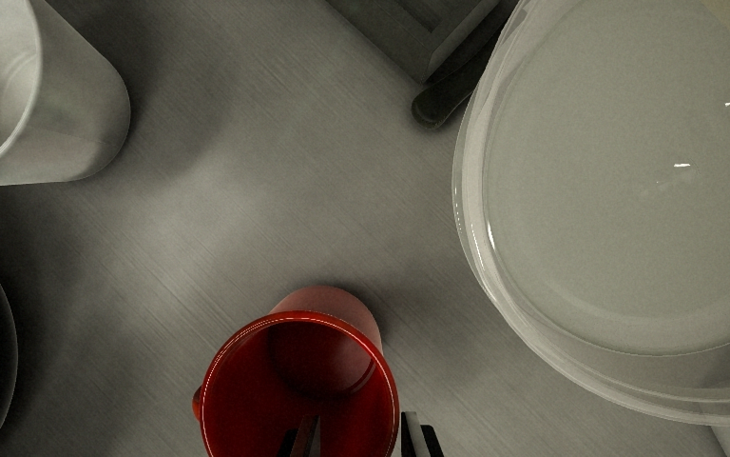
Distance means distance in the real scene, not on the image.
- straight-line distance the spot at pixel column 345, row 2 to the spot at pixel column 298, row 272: 0.182 meters
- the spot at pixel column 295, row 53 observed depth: 0.202 meters
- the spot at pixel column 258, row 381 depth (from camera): 0.172 meters
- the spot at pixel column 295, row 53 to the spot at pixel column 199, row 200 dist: 0.126 meters
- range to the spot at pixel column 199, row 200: 0.206 meters
